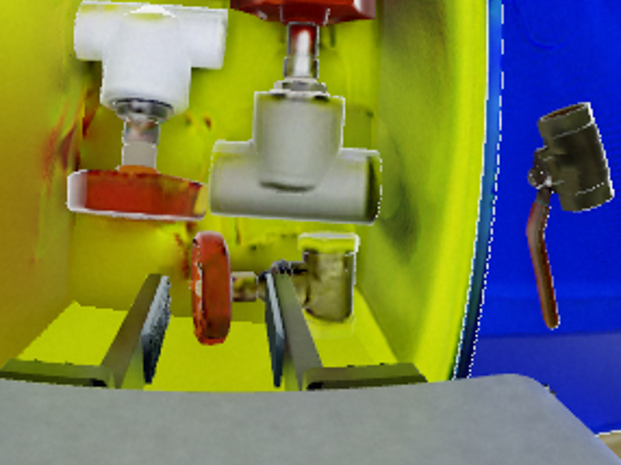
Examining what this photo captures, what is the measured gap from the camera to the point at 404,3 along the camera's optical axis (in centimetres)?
21.8

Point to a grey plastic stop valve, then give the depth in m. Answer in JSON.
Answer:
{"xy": [305, 116], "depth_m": 0.202}

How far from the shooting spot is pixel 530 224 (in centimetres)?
25.9

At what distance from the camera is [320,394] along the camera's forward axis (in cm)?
9.9

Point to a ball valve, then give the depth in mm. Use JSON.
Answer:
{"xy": [583, 172], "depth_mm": 239}

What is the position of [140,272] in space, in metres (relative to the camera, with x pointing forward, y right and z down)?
(0.240, -0.080, 0.020)

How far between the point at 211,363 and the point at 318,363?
0.299ft

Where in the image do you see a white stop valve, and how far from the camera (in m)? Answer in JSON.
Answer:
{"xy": [140, 53], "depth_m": 0.191}

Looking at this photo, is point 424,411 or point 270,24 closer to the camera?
point 424,411

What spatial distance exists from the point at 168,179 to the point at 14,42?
3.11 inches

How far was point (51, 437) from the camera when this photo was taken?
0.076 metres

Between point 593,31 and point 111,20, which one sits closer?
point 111,20

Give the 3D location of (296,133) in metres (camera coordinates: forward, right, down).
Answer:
(0.203, -0.005, -0.039)

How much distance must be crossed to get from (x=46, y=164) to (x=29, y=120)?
2.3 centimetres

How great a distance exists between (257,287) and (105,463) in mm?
150

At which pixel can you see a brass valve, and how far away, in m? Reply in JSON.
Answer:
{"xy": [335, 283], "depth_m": 0.226}

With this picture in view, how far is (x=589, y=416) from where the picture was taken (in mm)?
209

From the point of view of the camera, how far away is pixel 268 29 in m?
0.236

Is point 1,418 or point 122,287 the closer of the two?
point 1,418

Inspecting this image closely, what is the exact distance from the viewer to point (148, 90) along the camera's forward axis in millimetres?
192

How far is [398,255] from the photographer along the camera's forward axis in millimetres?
221
